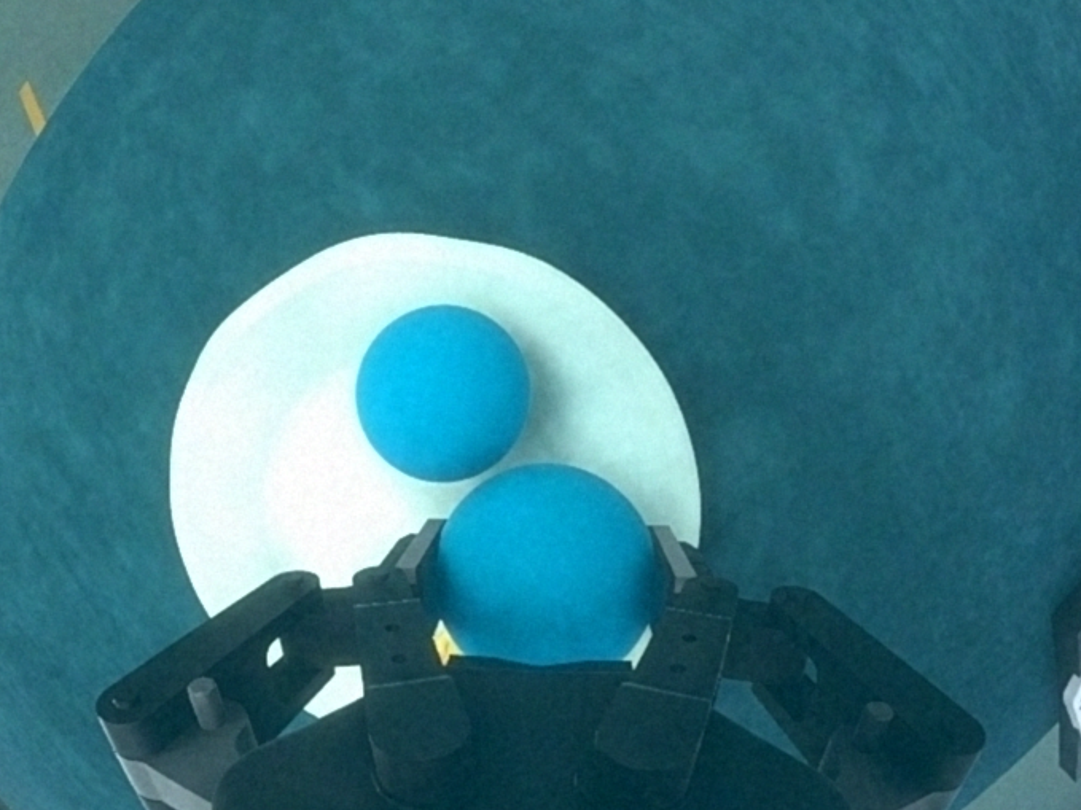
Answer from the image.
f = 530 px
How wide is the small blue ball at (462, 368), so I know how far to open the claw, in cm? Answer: About 4.7cm.
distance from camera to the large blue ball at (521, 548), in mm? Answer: About 116mm.
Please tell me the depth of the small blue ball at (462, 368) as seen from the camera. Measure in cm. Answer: About 12.6cm.
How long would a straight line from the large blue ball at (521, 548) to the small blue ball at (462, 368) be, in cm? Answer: About 4.5cm.
